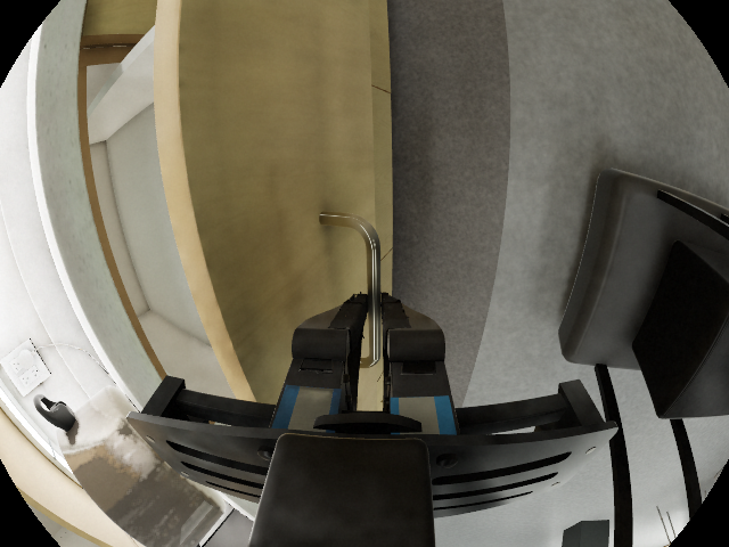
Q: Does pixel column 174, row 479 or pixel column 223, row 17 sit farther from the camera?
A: Pixel column 174, row 479
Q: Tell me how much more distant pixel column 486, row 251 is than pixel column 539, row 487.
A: Around 30.7 in
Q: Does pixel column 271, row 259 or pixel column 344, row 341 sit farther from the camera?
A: Pixel column 271, row 259
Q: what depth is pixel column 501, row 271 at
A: Around 33.3 in
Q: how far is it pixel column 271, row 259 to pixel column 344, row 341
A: Around 2.2 in
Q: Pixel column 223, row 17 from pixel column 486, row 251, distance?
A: Around 35.3 in
